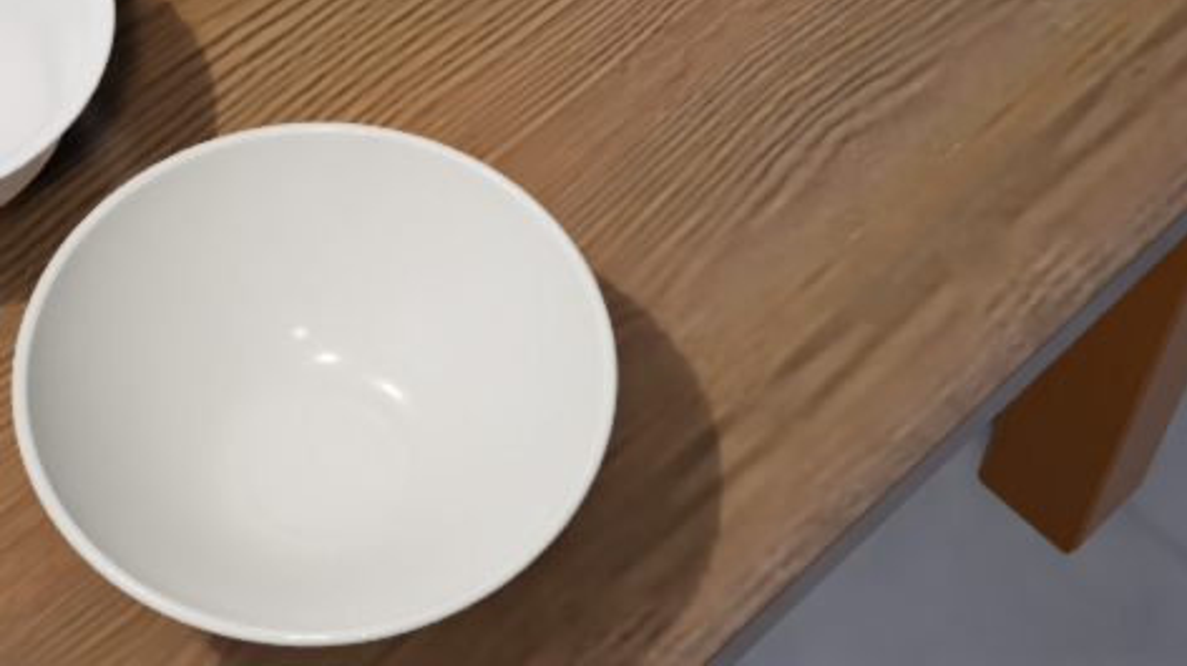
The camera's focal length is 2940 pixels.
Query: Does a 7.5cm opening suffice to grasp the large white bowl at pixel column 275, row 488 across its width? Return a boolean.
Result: false
